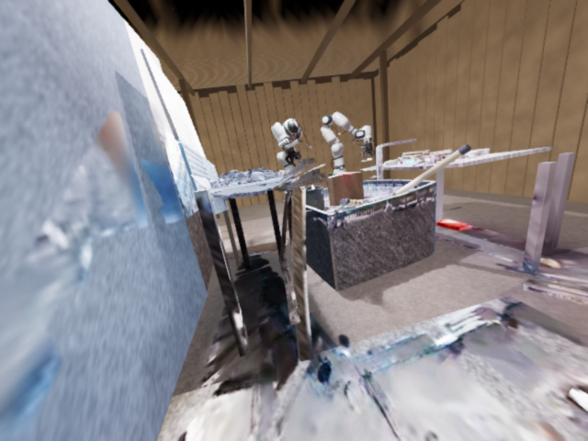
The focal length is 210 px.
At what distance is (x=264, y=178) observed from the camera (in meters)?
1.162

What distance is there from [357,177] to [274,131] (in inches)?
31.48

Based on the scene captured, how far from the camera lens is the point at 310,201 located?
5.448 feet

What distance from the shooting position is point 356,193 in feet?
6.046

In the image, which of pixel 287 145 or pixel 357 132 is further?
pixel 357 132

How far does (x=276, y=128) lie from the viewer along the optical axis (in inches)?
62.09

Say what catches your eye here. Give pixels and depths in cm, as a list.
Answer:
- sledgehammer (426, 175): 128.3 cm

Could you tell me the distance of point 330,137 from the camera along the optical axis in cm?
237.5

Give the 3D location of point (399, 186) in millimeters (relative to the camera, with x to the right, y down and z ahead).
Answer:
(956, -305, 1900)

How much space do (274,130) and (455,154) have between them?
45.96 inches

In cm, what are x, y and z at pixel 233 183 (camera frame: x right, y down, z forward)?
(-32.7, -20.2, 113.5)

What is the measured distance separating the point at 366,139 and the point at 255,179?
154.8 centimetres

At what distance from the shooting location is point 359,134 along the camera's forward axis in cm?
223.2

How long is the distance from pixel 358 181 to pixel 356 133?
2.410 ft

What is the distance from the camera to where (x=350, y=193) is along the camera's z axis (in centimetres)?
182.6

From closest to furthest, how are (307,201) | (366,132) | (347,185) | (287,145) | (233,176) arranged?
1. (233,176)
2. (287,145)
3. (307,201)
4. (347,185)
5. (366,132)

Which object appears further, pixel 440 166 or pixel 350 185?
pixel 350 185

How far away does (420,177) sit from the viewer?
1320 millimetres
